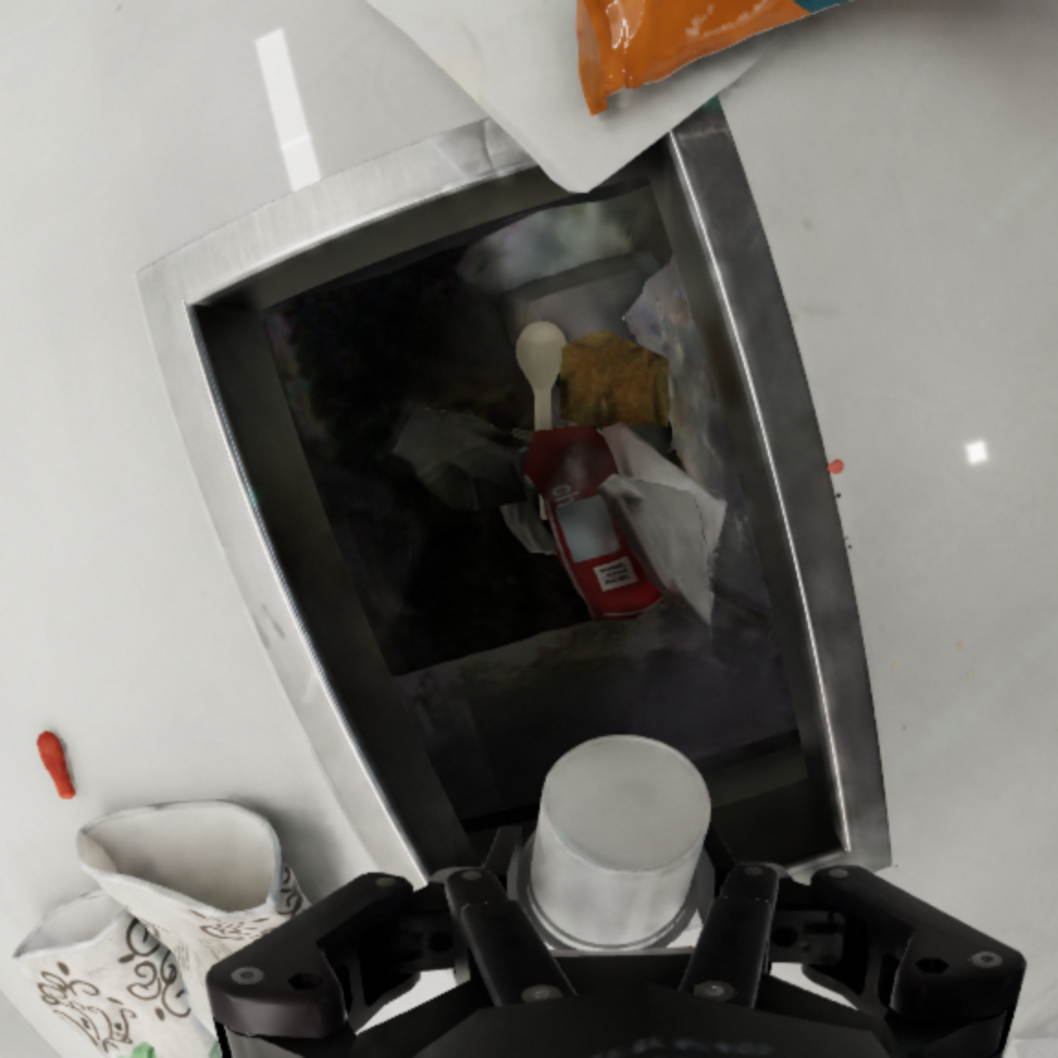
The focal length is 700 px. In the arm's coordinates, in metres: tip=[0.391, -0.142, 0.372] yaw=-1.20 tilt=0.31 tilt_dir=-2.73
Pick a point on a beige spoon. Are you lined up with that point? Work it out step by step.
Beige spoon: at (539, 370)
Going straight down, the gripper lands at: (591, 566)
Gap right in the image ≈ -0.036 m
Gap up in the image ≈ 0.130 m
Image right, in the arm's axes = (cos(yaw), sin(yaw)) = (cos(-1.20), sin(-1.20)) = (0.362, -0.932)
Image up, in the arm's axes = (-sin(yaw), cos(yaw)) = (0.932, 0.362)
Move = gap right · image right + gap up · image up = -0.036 · (0.362, -0.932) + 0.130 · (0.932, 0.362) = (0.108, 0.081) m
Goal = tip + move = (0.391, -0.142) + (0.108, 0.081) = (0.499, -0.061) m
Length of the move = √(0.108² + 0.081²) = 0.135 m
Lined up (within 0.02 m)? 0.135 ≥ 0.02, so no
